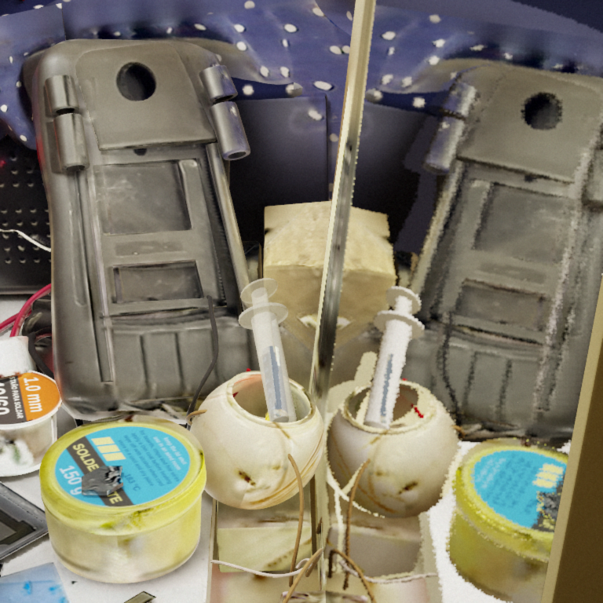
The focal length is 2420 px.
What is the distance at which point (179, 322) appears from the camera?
45.99 inches

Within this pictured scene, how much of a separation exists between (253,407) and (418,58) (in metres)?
0.342

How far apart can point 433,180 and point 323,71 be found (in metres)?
0.439

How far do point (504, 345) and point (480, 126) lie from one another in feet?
0.305

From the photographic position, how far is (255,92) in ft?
4.018

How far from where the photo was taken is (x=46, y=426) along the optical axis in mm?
1153

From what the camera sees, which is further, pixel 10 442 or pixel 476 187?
pixel 10 442

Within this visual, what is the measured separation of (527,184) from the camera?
23.83 inches

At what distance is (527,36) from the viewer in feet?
2.038

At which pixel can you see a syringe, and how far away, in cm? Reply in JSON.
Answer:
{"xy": [279, 403], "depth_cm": 111.9}

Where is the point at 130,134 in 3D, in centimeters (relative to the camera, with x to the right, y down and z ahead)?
(-8.3, -8.1, 117.3)

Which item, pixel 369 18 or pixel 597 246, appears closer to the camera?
pixel 597 246

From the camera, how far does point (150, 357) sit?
115.9 centimetres

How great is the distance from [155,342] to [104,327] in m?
0.026

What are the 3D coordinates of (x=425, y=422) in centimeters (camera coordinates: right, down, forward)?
(4.0, 3.9, 77.5)

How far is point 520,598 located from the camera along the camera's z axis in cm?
57.5

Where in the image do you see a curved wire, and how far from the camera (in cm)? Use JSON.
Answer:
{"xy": [302, 498], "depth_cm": 111.1}

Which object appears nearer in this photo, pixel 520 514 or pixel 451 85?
pixel 520 514

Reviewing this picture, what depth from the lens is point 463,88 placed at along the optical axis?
2.417 ft
